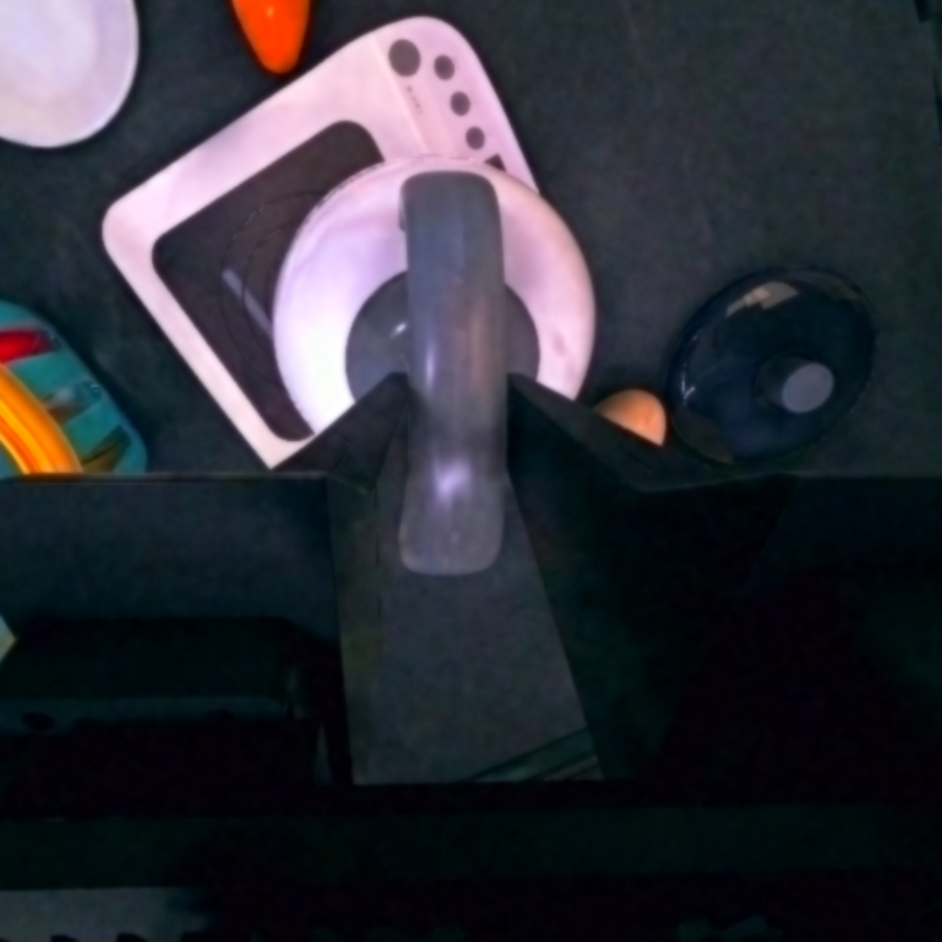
Q1. Operator question: is the black pot lid near x=782, y=400 to the gripper's left in this view?
[1] Yes
[2] No
A1. 2

Q2. How far away from the viewer does the white round plate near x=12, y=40 sit?
[1] 21.9 centimetres
[2] 15.6 centimetres
[3] 43.4 centimetres
[4] 30.8 centimetres
A2. 1

Q3. If you want to line up with the white round plate, is it a left or a right move?
[1] left
[2] right
A3. 1

Q4. How much farther forward along the gripper's axis is the black pot lid near x=782, y=400 than the fingertips?
[1] 11.9 centimetres
[2] 6.6 centimetres
A4. 1

Q5. The black pot lid near x=782, y=400 relative to the end effector axis, up/down, as seen from the wrist camera?
[1] 7.1 centimetres down
[2] 7.1 centimetres up
A5. 1

Q6. How much higher or lower than the tool line is the white round plate, as seen by the wrist camera?
[1] 8.3 centimetres down
[2] 8.3 centimetres up
A6. 2

